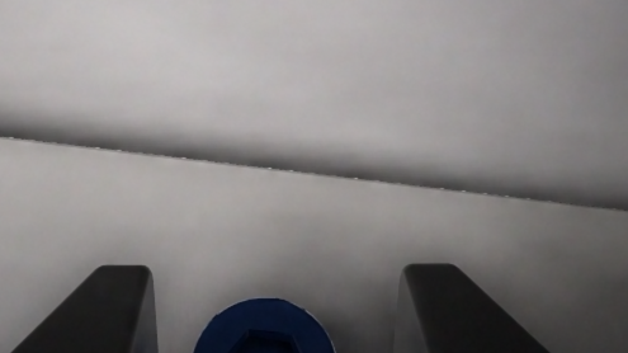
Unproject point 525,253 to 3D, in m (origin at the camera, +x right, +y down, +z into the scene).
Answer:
(0.022, 0.008, 0.100)

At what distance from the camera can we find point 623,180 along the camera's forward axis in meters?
0.12

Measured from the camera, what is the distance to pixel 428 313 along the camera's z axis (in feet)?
0.22

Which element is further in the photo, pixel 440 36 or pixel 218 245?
pixel 440 36

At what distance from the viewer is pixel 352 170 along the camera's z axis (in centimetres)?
11.6

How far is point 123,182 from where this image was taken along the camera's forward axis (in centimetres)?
10.0

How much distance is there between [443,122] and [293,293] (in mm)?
33

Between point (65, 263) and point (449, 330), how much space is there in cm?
4.7

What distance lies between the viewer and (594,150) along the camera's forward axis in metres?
0.12

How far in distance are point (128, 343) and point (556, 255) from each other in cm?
5.3

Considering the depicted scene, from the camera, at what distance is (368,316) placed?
9.8cm

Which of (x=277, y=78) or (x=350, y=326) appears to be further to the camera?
(x=277, y=78)

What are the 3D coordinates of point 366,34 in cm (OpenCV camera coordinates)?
(0.6, -1.8, 12.1)

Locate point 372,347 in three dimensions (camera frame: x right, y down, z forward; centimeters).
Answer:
(0.6, 1.7, 9.7)

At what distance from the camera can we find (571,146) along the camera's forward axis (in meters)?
0.12

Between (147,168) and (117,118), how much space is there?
1.8 cm

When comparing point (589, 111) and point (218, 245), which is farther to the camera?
point (589, 111)

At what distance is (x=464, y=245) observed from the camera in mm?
100

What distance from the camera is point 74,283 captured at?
0.10 metres

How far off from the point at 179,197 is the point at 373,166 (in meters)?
0.03
